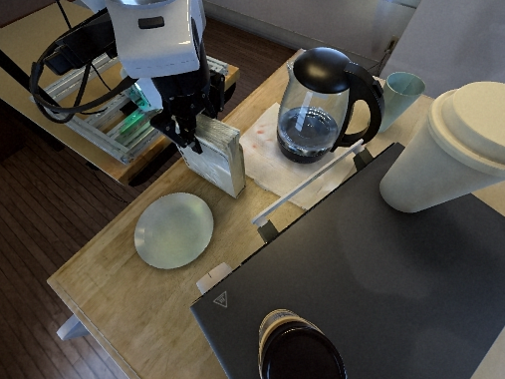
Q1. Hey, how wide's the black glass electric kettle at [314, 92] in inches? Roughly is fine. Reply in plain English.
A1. Somewhere near 8 inches.

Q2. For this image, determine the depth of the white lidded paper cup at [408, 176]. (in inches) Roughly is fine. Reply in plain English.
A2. Looks like 8 inches.

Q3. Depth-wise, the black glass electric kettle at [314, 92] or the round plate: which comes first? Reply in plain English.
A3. The black glass electric kettle is the nearer one.

